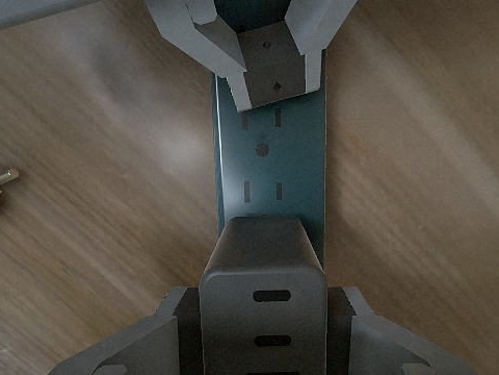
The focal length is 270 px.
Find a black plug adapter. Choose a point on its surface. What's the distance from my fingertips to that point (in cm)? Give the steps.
Where the fingertips would meet: pixel (264, 304), depth ≈ 9.0 cm
Black plug adapter: pixel (276, 314), depth ≈ 6.3 cm
Ahead = object depth - fingertip depth = 6.3 - 9.0 = -2.7 cm
Right of the fingertips ≈ 0.3 cm
Down from the fingertips ≈ -0.9 cm
Straight-line distance = sqrt(ahead^2 + right^2 + down^2) = sqrt((-2.7)^2 + 0.3^2 + (-0.9)^2) = 2.9 cm
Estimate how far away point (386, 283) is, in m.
0.15
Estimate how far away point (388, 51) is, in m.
0.14
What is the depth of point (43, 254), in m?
0.14
